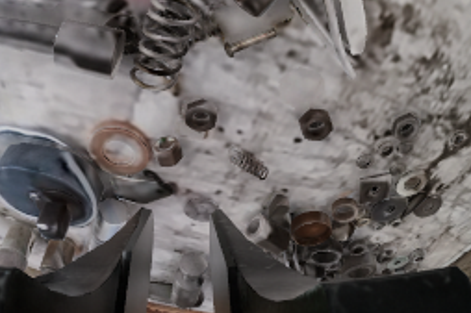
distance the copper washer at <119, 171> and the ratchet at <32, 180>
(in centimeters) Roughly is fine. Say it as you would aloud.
Five centimetres.
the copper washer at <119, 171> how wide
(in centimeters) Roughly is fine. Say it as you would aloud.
Three centimetres.
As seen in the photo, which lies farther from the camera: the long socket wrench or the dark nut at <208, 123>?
The dark nut.
